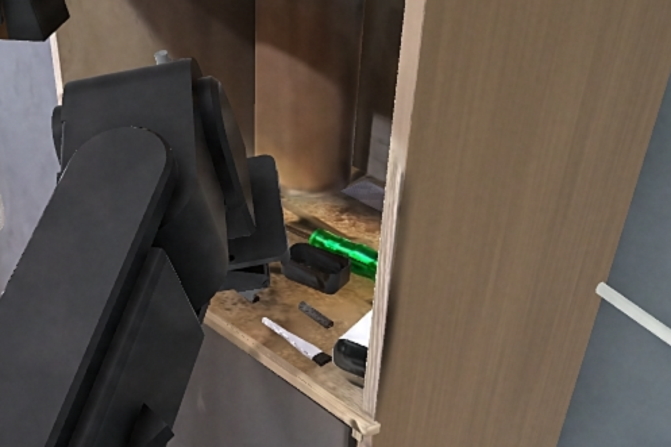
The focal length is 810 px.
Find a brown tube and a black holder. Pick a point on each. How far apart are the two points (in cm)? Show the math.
Brown tube: at (305, 84), depth ~ 76.6 cm
Black holder: at (315, 273), depth ~ 67.9 cm
Difference across the image ~ 18.5 cm
Depth difference = 76.6 - 67.9 = 8.7 cm
Straight-line distance = sqrt(difference across the image**2 + depth difference**2) = sqrt(18.5**2 + 8.7**2) = 20.4 cm
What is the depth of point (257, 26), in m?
0.771
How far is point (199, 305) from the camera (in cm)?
34.9
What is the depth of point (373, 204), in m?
0.827
